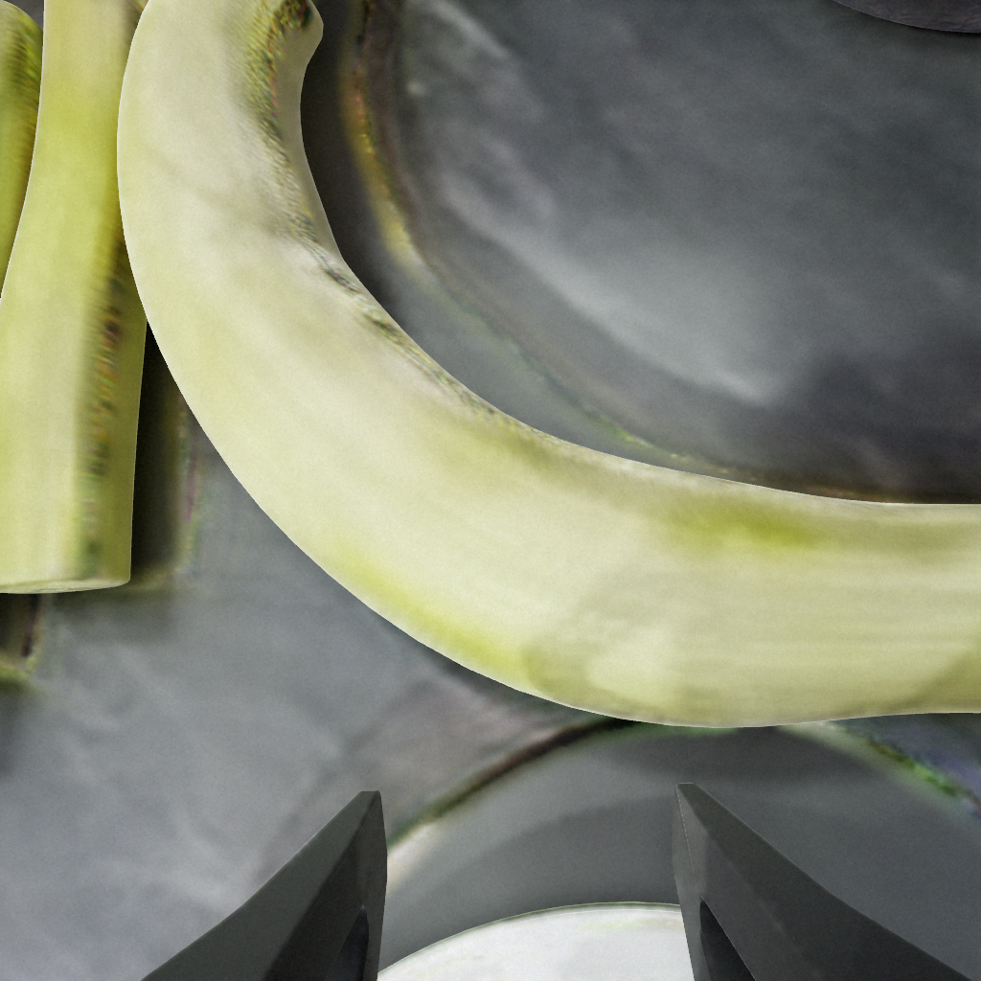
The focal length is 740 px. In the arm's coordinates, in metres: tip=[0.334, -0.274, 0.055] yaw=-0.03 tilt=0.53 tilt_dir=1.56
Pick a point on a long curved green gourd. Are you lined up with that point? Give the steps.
Long curved green gourd: at (229, 299)
Going straight down, the gripper lands at: (526, 752)
Offset right in the picture: about -0.054 m
Offset up in the picture: about 0.092 m
Picture right, in the arm's axes = (cos(yaw), sin(yaw)) = (cos(-0.03), sin(-0.03)) = (1.000, -0.030)
Picture up, in the arm's axes = (-sin(yaw), cos(yaw)) = (0.030, 1.000)
Move = offset right * picture right + offset up * picture up = -0.054 * (1.000, -0.030) + 0.092 * (0.030, 1.000) = (-0.051, 0.094) m
New position = tip + move = (0.334, -0.274) + (-0.051, 0.094) = (0.283, -0.180) m
Length of the move = sqrt((-0.051)^2 + 0.094^2) = 0.107 m
Lined up (within 0.02 m)? 0.107 >= 0.02, so no
